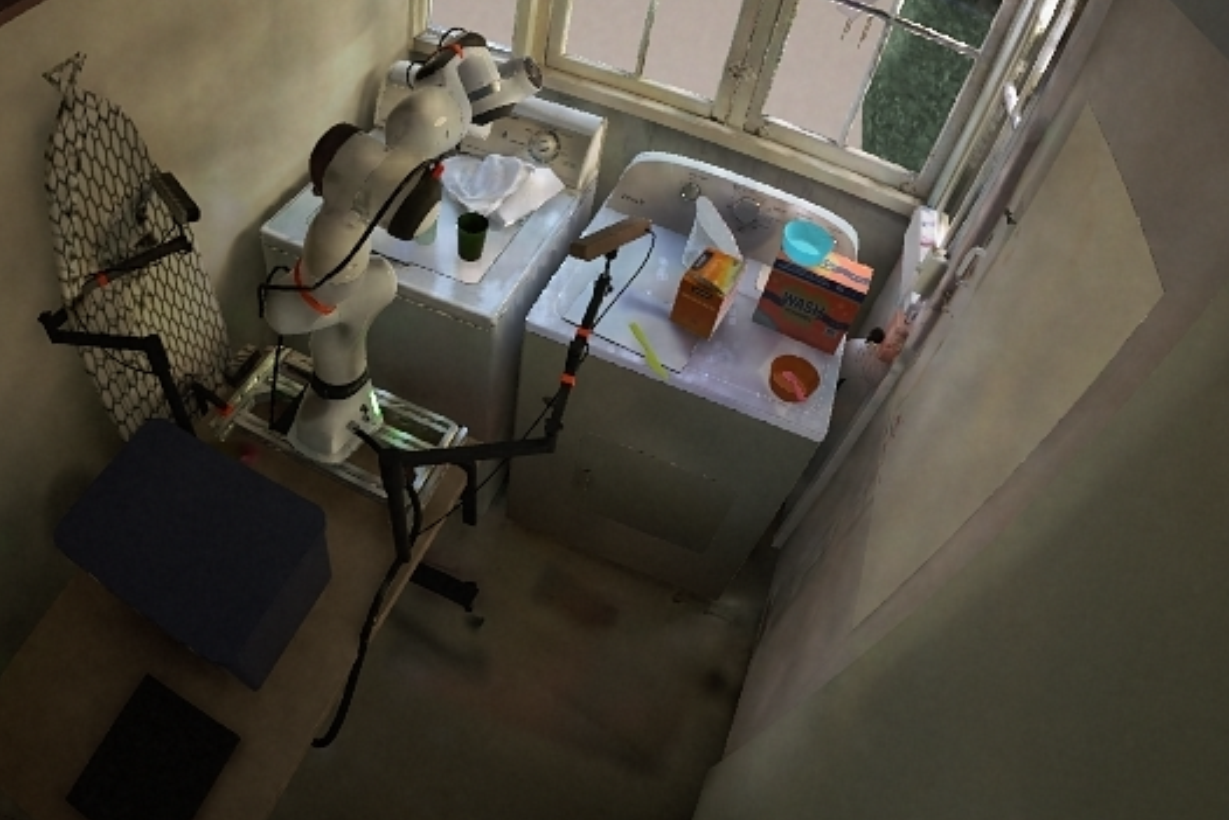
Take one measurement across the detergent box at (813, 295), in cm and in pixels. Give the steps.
Actual size ≈ 21.9 cm
Edges: (768, 276), (854, 313)
Size in the image = √((854 − 768)² + (313 − 276)²) = 94 px
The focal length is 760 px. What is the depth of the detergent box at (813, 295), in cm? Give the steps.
Distance = focal length × actual size ÷ size in the image = 760 × 21.9 ÷ 94 = 177.1 cm
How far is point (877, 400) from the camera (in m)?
1.912
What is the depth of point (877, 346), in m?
1.872
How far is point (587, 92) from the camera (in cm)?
218.3
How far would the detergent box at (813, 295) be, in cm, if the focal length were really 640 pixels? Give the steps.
Distance = focal length × actual size ÷ size in the image = 640 × 21.9 ÷ 94 = 149.1 cm
